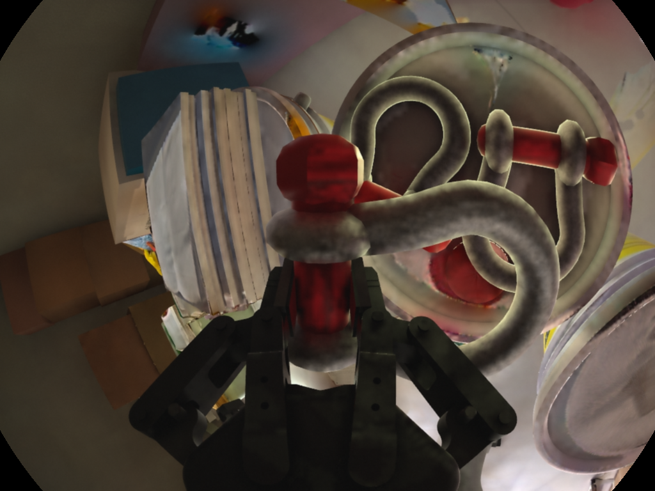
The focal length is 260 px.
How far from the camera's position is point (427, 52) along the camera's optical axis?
0.182 metres

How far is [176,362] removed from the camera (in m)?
0.077

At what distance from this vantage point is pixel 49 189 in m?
0.759

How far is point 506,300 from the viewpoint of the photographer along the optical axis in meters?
0.203

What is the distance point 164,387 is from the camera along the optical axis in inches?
2.68

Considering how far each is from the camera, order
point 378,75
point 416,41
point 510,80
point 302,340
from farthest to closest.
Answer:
point 378,75 → point 416,41 → point 510,80 → point 302,340

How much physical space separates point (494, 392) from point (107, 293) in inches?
73.58

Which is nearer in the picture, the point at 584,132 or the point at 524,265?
the point at 524,265

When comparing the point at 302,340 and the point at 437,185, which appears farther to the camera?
the point at 437,185

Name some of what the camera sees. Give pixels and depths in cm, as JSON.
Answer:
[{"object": "shackle", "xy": [313, 170], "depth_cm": 9.3}]

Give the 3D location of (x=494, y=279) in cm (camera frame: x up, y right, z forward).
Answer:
(-2.9, 14.2, 18.8)

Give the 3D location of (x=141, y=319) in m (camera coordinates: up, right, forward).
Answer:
(-0.489, -1.218, 1.348)

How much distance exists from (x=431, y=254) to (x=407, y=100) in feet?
0.485

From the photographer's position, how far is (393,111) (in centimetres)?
22.3

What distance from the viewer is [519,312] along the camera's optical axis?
10.1 cm

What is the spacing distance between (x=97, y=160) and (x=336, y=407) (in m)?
1.486

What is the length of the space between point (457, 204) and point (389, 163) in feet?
0.537

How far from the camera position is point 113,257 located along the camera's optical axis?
130.7cm
